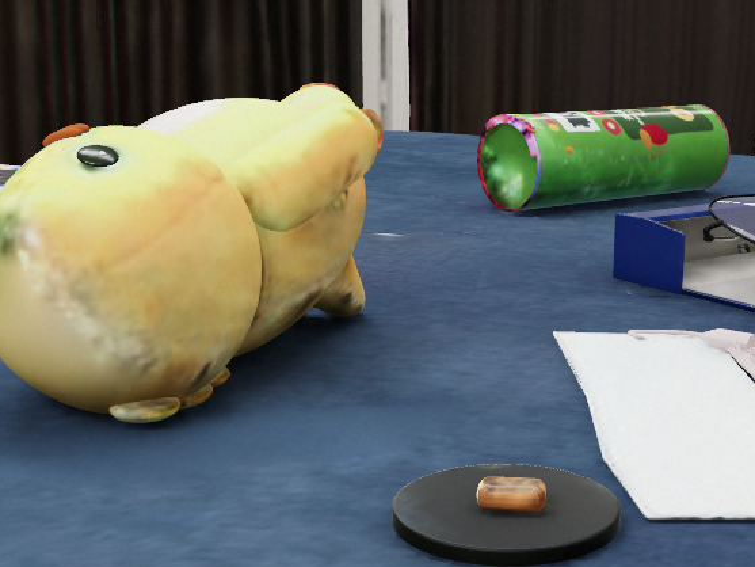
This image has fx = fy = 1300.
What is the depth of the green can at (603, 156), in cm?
94.3
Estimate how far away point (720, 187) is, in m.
1.07
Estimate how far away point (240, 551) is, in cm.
35.0
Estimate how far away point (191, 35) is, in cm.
140.1
